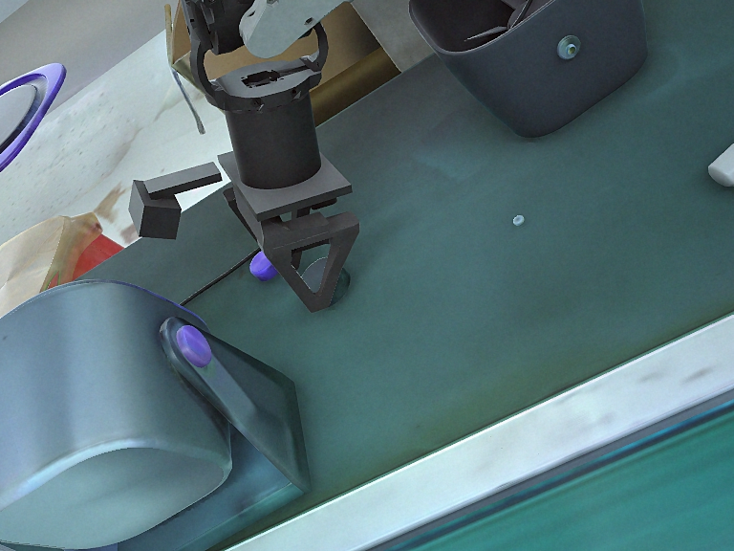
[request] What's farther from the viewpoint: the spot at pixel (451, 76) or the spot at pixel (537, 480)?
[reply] That's the spot at pixel (451, 76).
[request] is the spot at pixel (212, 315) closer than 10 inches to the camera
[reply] nope
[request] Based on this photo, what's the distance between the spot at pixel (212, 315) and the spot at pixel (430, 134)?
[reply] 9.4 inches
